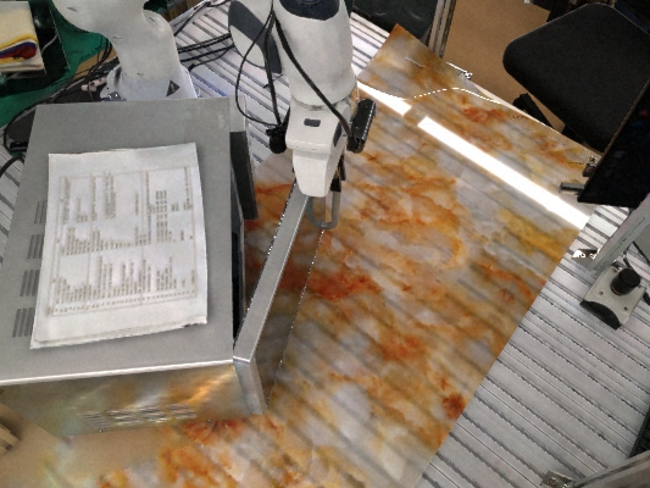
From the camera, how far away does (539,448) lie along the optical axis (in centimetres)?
92.1

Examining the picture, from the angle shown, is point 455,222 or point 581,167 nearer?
point 455,222

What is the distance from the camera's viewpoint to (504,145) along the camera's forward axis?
124.3cm

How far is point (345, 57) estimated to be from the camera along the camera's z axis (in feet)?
2.281

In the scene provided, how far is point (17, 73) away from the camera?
1.278 metres

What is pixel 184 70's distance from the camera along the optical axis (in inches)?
47.69

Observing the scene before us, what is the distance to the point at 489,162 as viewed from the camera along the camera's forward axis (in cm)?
121.8

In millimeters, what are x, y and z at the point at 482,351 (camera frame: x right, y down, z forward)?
(275, 189, 1000)

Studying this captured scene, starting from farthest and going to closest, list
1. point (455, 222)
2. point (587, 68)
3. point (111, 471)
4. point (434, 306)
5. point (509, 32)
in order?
point (509, 32) > point (587, 68) > point (455, 222) > point (434, 306) > point (111, 471)

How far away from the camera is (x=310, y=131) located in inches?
29.15

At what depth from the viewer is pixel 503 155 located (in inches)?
48.39

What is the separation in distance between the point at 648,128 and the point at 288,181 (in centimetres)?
65.5

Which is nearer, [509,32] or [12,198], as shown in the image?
[12,198]

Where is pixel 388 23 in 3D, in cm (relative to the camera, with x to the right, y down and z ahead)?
(18.1, -62.9, 164.6)

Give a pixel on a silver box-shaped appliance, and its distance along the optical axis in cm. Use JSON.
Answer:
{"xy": [239, 375], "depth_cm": 75.4}

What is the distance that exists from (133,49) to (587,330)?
0.957m

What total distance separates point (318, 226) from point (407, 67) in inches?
21.03

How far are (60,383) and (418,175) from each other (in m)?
0.775
